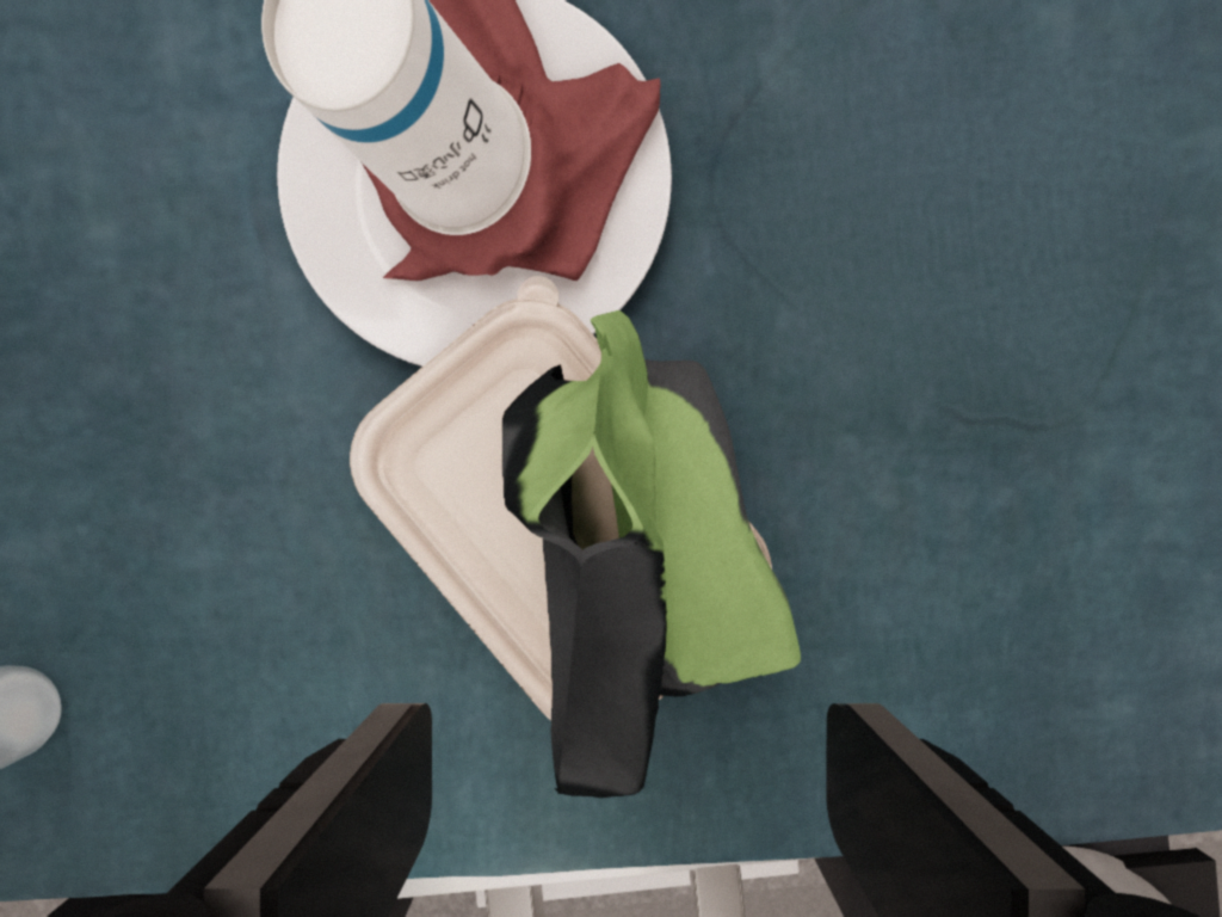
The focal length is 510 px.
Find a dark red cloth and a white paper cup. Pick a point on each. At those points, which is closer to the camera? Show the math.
Dark red cloth: pixel (582, 124), depth: about 25.1 cm
White paper cup: pixel (331, 48), depth: about 16.0 cm
Compare the depths: 16.0 < 25.1
Closer: white paper cup
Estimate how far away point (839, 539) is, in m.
0.28
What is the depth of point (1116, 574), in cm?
28.0
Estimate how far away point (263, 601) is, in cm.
27.8
